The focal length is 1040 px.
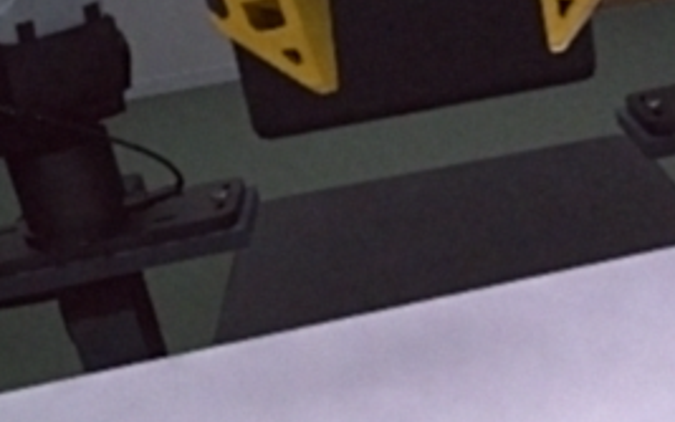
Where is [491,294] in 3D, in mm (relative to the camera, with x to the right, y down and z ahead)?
(77, 42, 519)

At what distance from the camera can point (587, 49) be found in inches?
49.30

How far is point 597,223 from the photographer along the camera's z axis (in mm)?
1013

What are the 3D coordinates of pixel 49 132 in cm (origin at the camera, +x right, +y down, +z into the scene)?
(-16.9, -4.7, 64.1)

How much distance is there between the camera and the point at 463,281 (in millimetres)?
961

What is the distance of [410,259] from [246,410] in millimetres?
569

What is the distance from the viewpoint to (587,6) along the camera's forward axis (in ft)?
0.931

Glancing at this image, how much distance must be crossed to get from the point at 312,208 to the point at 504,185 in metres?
0.223

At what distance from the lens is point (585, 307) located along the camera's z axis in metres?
0.485

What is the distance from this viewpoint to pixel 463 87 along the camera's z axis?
1269mm

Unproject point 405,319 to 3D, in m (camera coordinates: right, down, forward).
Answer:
(0.034, 0.053, 0.517)

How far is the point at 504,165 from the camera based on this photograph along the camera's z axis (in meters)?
1.213

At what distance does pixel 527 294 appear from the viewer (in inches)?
20.08

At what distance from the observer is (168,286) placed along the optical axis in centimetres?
220.0
